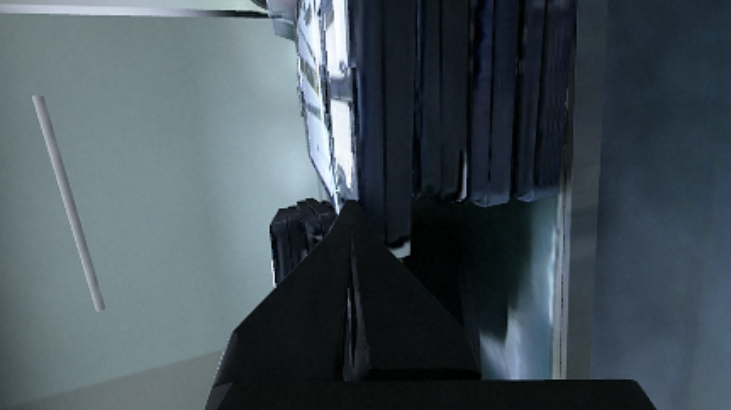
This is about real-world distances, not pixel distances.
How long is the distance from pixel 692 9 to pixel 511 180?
19.4cm

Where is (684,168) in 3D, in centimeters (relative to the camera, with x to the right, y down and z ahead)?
(23.5, -2.8, 19.6)

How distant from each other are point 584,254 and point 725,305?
143 mm

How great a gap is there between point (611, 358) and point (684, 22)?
0.967 ft

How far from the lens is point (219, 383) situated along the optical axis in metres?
0.041

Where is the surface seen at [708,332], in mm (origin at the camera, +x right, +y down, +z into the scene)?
(253, 94, 204)

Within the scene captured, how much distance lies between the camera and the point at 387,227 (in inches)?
4.90

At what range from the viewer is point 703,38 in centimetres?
17.4

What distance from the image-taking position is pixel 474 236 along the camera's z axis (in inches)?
8.78

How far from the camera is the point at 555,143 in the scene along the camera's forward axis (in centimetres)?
13.6

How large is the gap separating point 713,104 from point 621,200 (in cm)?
8.8

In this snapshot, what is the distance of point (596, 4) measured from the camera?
123mm

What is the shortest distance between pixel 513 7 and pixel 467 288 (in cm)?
21.3

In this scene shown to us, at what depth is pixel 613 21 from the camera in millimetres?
216

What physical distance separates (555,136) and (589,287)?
91mm

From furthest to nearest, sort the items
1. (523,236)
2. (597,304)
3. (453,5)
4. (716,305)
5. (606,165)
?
1. (597,304)
2. (606,165)
3. (716,305)
4. (523,236)
5. (453,5)

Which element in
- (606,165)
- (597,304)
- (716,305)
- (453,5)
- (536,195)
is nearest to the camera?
(453,5)

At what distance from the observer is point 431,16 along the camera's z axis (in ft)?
0.327

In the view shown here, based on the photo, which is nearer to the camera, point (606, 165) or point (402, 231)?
point (402, 231)

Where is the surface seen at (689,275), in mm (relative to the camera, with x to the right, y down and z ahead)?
(245, 52, 206)

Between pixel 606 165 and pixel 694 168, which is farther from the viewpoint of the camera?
pixel 606 165

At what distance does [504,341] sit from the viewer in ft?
0.690
